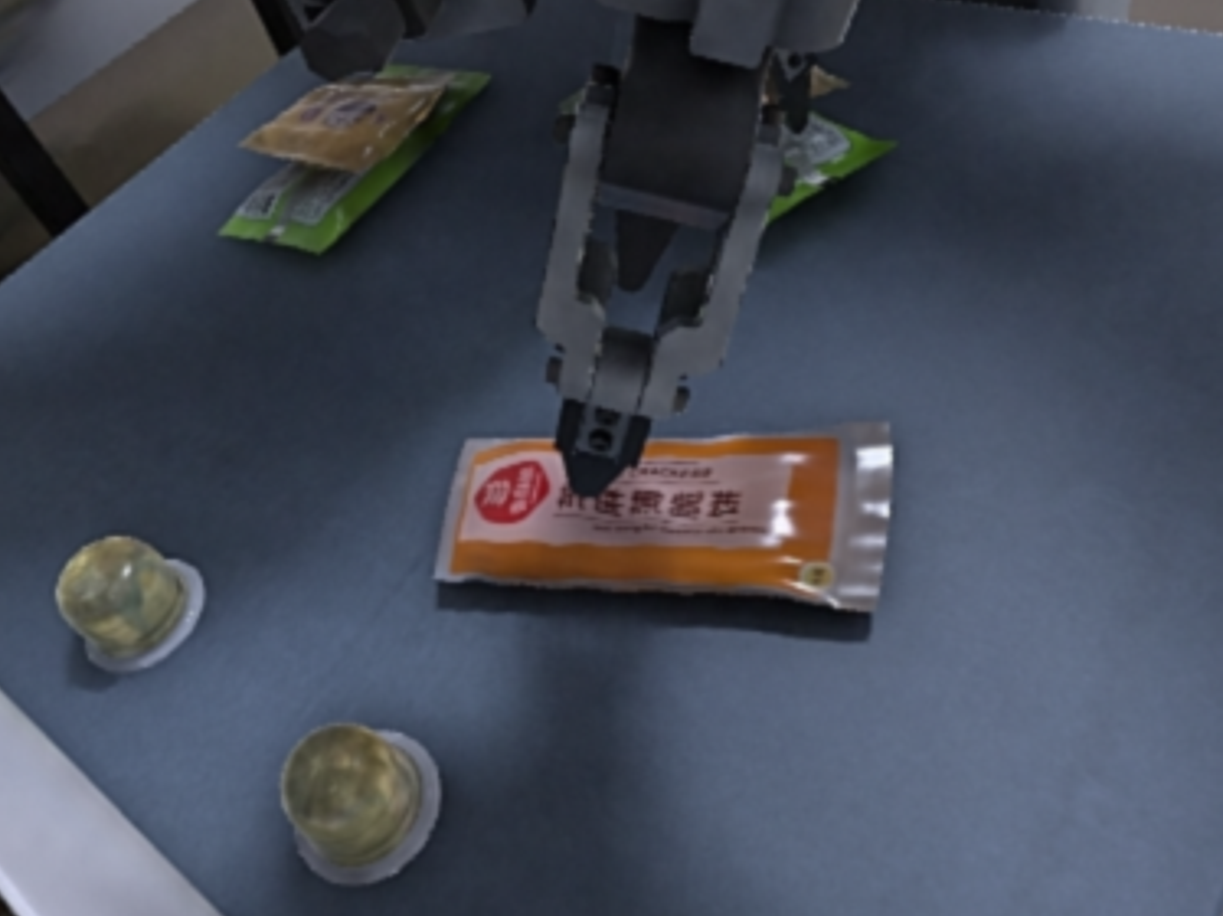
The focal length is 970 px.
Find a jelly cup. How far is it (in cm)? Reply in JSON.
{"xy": [338, 803], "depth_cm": 26.8}
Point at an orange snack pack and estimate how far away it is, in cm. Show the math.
Position in the image: (783, 538)
Endpoints: (452, 486), (889, 518)
Apparent size = √((889 - 452)² + (518 - 486)²) = 438 px
True size ≈ 15.0 cm
Depth = focal length · true size / apparent size = 970 · 15.0 / 438 = 33.2 cm
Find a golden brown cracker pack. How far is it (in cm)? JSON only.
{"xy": [344, 139], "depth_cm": 47.7}
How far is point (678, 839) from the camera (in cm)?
27.4
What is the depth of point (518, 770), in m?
0.30
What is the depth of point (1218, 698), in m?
0.26
